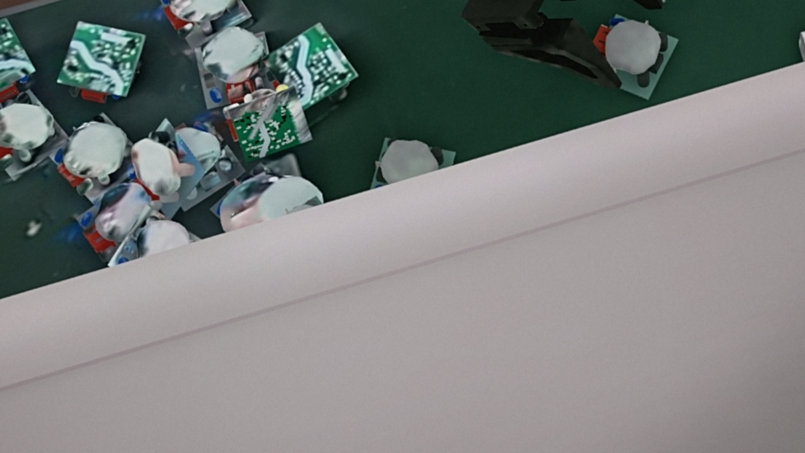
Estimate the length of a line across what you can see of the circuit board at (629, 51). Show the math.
Physical span ≈ 4.6 cm
Edge pixels: (596, 35), (663, 69)
Apparent span = √((663 - 596)² + (69 - 35)²) = 75 px
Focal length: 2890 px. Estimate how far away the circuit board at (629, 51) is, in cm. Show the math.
Depth = focal length × physical span / apparent span = 2890 × 4.6 / 75 = 177.3 cm
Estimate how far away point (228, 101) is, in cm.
180.0
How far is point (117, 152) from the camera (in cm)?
177.4
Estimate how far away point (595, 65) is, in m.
1.73
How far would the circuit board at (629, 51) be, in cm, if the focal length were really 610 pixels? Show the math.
Depth = focal length × physical span / apparent span = 610 × 4.6 / 75 = 37.4 cm
